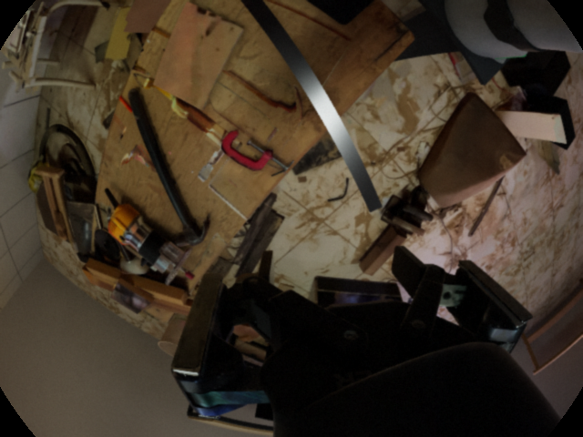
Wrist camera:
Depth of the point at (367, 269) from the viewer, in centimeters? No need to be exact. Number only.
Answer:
117
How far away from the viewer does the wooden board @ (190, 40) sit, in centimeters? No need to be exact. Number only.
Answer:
26
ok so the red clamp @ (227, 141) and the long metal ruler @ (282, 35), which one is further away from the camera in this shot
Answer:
red clamp
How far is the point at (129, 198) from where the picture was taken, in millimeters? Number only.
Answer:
433
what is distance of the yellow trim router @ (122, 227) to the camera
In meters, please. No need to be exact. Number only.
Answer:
0.39
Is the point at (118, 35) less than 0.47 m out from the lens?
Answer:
no
